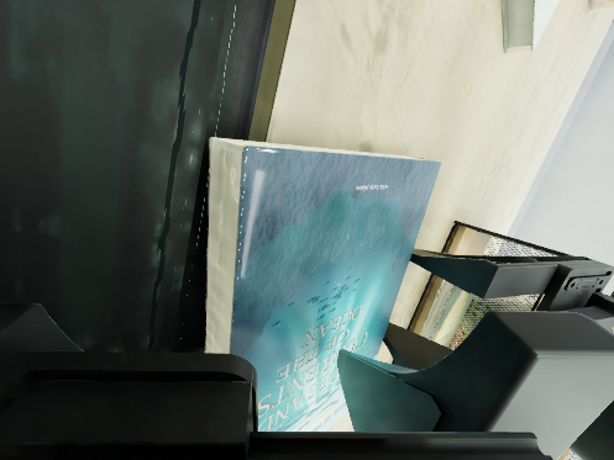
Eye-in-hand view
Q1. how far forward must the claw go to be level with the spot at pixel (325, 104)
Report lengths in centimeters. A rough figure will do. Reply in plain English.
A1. Around 4cm to go.

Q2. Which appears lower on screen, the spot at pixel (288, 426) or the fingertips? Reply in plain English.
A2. In the photo, the spot at pixel (288, 426) appears lower than the fingertips.

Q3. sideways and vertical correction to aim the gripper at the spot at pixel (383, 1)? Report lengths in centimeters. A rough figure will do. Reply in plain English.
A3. Just 5cm to the right and 17cm up.

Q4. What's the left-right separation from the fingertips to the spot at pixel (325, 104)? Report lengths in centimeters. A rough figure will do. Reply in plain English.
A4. 3cm to the right, approximately.

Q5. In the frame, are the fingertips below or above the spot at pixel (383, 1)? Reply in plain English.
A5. In the frame, the fingertips are below the spot at pixel (383, 1).

